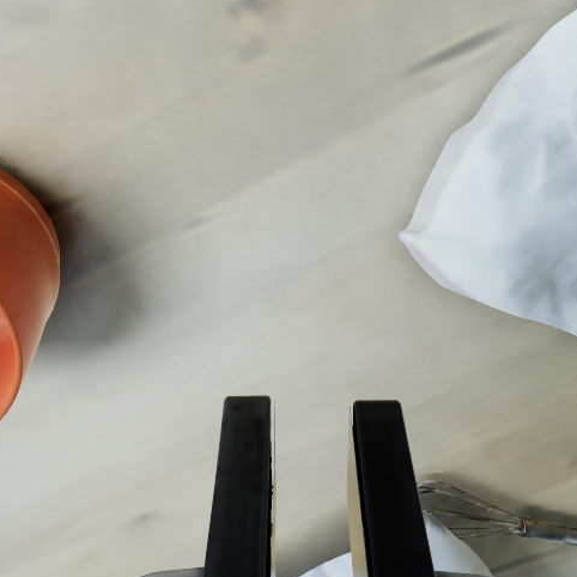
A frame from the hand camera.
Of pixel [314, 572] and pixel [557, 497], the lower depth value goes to pixel [314, 572].
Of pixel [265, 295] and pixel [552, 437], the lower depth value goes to pixel [265, 295].
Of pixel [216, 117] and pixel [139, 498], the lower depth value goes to pixel [216, 117].
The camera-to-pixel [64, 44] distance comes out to 0.18 m.
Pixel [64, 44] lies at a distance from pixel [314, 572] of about 0.18 m.
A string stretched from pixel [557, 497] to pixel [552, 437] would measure 0.03 m.
